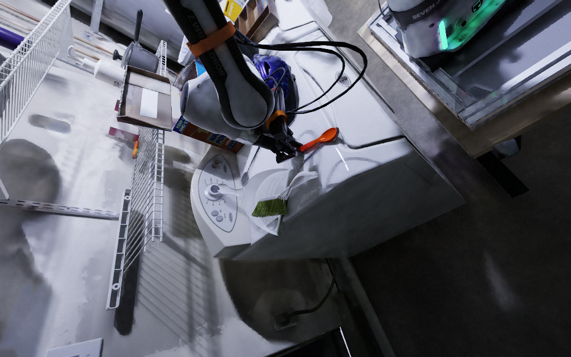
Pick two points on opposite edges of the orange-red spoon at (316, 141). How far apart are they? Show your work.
Real span: about 12.4 cm
Edge pixels: (301, 151), (336, 130)
Span in pixels = sqrt((336 - 301)^2 + (151 - 130)^2) = 41 px
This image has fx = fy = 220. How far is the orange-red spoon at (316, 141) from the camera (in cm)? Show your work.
Distance = focal length * real span / span in pixels = 220 * 12.4 / 41 = 66.5 cm
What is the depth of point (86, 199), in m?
0.801
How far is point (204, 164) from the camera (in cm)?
88.2
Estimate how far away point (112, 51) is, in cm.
138.3
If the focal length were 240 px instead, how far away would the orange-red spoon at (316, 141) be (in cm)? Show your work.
Distance = focal length * real span / span in pixels = 240 * 12.4 / 41 = 72.6 cm
